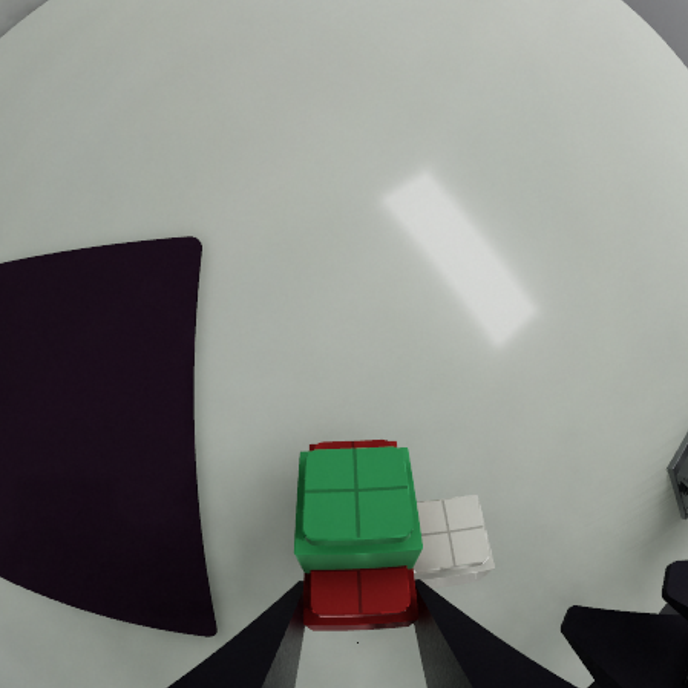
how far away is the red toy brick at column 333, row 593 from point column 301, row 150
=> About 220 mm
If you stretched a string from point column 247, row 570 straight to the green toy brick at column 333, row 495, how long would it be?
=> About 140 mm
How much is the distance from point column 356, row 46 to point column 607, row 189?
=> About 234 mm
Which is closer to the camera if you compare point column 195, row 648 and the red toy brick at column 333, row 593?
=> The red toy brick at column 333, row 593
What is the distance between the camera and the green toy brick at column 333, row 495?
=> About 82 mm
